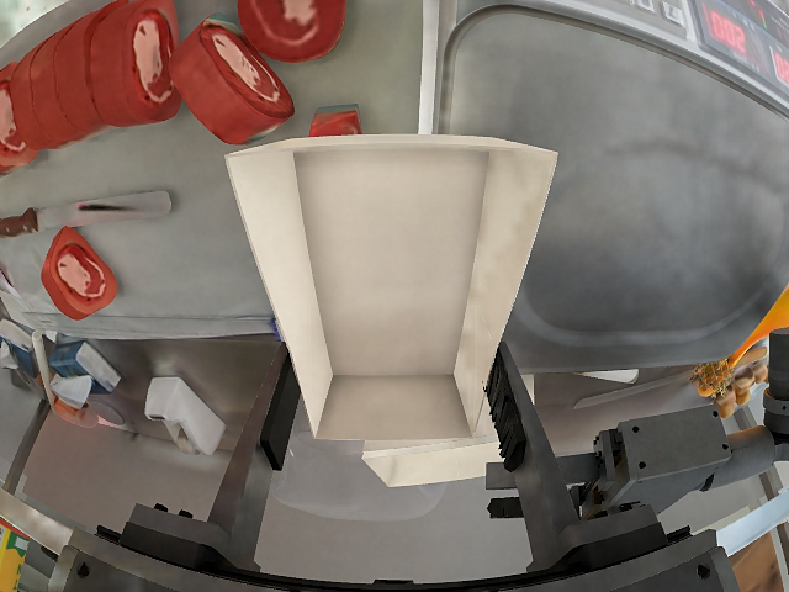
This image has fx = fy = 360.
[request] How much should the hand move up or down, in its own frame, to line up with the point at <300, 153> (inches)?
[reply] 3.2 in up
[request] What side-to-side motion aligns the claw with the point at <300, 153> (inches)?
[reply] 1.2 in to the left
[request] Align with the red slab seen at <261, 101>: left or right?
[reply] Left
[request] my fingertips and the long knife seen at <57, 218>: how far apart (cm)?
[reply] 38.1 cm
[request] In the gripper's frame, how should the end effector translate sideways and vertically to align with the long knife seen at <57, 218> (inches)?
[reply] 13.7 in to the left, then 1.3 in up
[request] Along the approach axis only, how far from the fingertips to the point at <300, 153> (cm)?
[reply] 1.2 cm
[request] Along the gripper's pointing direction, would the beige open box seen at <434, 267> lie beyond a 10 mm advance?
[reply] Yes
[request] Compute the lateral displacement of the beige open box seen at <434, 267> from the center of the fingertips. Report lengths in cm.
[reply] 1.7 cm to the right
